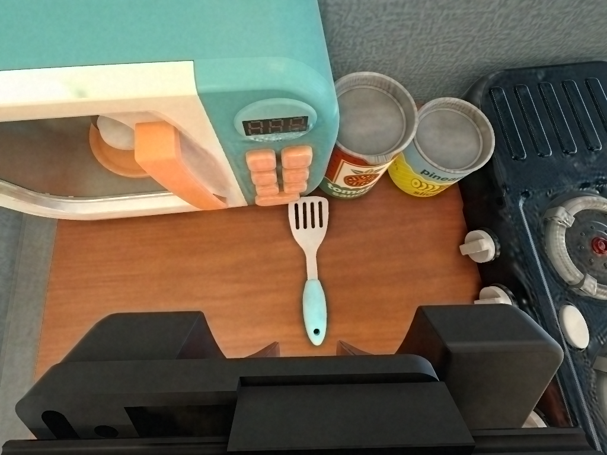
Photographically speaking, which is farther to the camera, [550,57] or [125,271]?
[550,57]

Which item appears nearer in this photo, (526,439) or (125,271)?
(526,439)

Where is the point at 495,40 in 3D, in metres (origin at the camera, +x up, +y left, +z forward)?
(0.158, -0.162, 0.222)

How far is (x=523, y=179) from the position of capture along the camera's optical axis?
8.45 inches

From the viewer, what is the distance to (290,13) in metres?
0.111

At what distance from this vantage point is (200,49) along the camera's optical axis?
10.1 cm

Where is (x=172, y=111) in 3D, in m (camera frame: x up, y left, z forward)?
(0.047, 0.053, 0.107)

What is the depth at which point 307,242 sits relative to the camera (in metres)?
0.236

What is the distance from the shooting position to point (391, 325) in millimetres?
226

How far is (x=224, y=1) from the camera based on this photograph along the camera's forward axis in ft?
0.349

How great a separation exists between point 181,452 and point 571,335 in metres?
0.262

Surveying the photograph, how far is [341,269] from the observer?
235mm

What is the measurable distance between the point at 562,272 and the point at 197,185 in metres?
0.264

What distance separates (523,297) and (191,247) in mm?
269

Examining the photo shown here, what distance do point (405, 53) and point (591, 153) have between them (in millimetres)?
180

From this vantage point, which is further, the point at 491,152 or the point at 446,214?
the point at 446,214

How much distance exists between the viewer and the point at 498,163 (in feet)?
0.711

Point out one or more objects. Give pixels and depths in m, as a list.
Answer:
- spatula (311, 309): 0.217 m
- pineapple can (460, 127): 0.215 m
